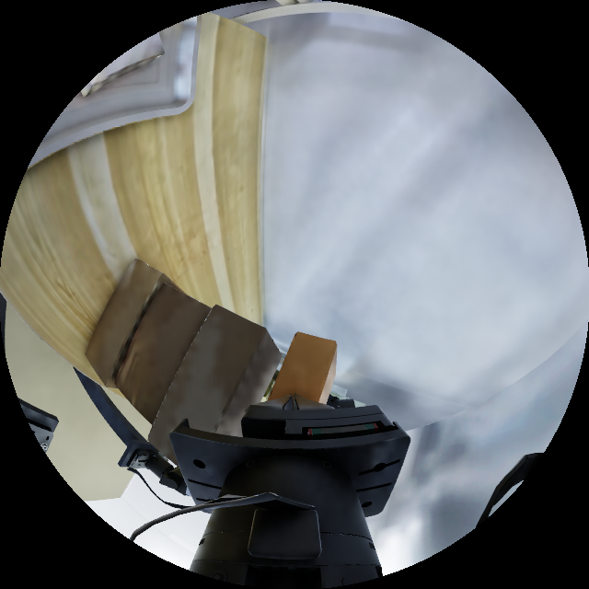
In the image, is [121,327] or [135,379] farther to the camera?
[121,327]

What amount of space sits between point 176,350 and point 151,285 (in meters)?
0.097

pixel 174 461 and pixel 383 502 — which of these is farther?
pixel 174 461

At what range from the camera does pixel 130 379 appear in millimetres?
178

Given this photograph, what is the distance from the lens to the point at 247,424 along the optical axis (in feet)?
0.256

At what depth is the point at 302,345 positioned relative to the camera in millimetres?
192

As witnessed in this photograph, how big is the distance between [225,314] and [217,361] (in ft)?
0.148

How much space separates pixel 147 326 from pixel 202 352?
104mm

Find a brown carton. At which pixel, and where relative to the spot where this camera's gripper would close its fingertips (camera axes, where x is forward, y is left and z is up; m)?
(116, 342), offset (0.031, 0.231, 0.028)

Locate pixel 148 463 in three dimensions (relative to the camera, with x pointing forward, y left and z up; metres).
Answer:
(0.311, 0.395, -0.457)

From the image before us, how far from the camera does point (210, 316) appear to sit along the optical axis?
0.608 ft

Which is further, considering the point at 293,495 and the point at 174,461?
the point at 174,461

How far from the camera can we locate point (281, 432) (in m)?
0.078

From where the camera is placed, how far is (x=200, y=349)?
6.72 inches

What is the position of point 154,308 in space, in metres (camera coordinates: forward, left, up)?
(0.214, 0.177, -0.018)

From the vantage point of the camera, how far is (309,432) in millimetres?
69

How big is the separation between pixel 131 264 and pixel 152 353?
152 millimetres

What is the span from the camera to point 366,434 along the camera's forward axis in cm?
6.7
